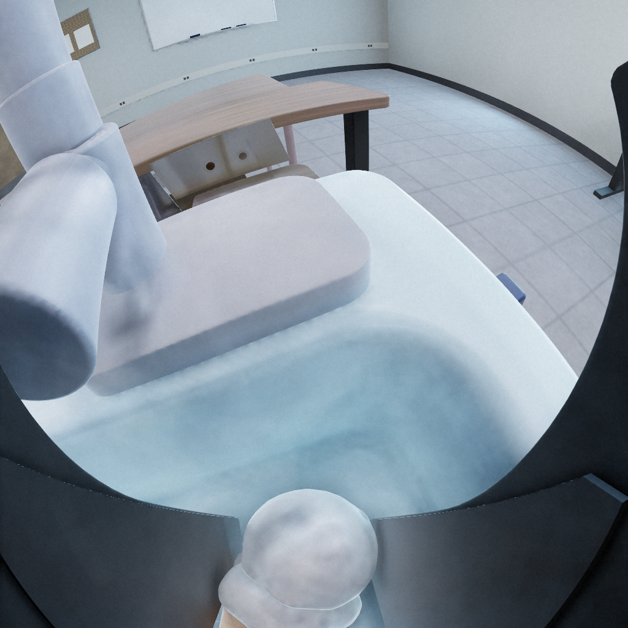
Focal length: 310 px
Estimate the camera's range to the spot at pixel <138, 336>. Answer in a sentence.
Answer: From the look of it, the spot at pixel <138, 336> is 6.4 centimetres from the camera.
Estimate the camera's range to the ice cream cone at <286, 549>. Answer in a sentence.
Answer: From the look of it, the ice cream cone at <286, 549> is 5.6 centimetres from the camera.
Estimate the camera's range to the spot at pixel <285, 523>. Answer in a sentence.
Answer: From the look of it, the spot at pixel <285, 523> is 6.2 centimetres from the camera.
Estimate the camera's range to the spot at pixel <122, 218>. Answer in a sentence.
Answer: From the look of it, the spot at pixel <122, 218> is 6.1 centimetres from the camera.
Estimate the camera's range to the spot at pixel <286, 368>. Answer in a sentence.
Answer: From the look of it, the spot at pixel <286, 368> is 7.5 centimetres from the camera.
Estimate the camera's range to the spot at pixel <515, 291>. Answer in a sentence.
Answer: From the look of it, the spot at pixel <515, 291> is 12.0 centimetres from the camera.
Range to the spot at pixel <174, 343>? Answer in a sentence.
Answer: The depth of the spot at pixel <174, 343> is 6.2 centimetres.
